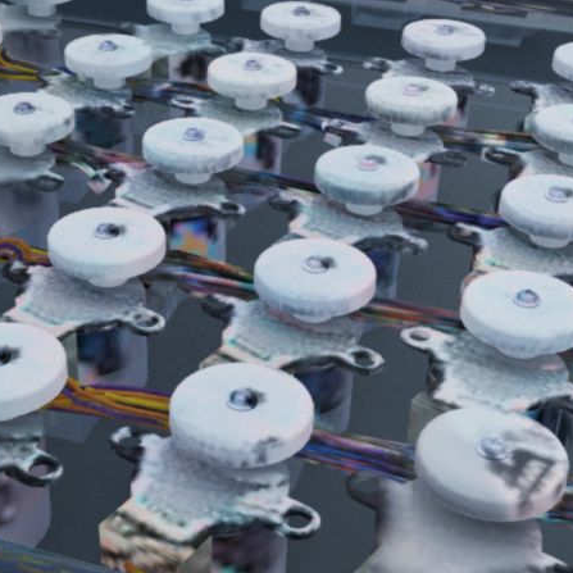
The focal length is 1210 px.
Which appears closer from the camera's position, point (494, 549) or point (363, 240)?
point (494, 549)

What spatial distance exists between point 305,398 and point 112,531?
3.5 centimetres

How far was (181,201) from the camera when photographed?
10.13 inches

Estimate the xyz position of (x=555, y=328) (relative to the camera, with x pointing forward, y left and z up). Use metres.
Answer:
(0.203, -0.045, -0.007)

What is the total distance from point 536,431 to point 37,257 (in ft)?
0.37

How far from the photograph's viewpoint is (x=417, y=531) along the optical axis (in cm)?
17.3

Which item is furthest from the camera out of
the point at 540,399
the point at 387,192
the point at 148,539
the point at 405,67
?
the point at 405,67

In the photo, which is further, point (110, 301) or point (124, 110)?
point (124, 110)

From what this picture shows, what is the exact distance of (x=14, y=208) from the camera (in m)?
0.27

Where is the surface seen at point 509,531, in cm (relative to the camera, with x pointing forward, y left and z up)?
(17.4, -3.2, -3.5)

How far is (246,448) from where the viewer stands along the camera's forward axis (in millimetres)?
174

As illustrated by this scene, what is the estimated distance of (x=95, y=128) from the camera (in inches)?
11.82

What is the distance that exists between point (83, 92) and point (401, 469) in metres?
0.15

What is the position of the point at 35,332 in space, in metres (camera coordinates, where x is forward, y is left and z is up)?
(0.196, 0.041, -0.007)

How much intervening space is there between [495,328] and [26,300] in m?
0.09

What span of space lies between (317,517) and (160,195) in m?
0.10

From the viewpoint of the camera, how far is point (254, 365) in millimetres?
191

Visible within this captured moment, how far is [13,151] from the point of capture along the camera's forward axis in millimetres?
274

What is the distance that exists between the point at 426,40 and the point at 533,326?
13.6 cm

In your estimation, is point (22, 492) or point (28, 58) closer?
point (22, 492)

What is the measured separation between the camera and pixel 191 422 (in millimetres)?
178

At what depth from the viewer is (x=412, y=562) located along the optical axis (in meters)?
0.17

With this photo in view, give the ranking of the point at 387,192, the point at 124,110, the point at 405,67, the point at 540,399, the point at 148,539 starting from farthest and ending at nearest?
the point at 405,67
the point at 124,110
the point at 387,192
the point at 540,399
the point at 148,539
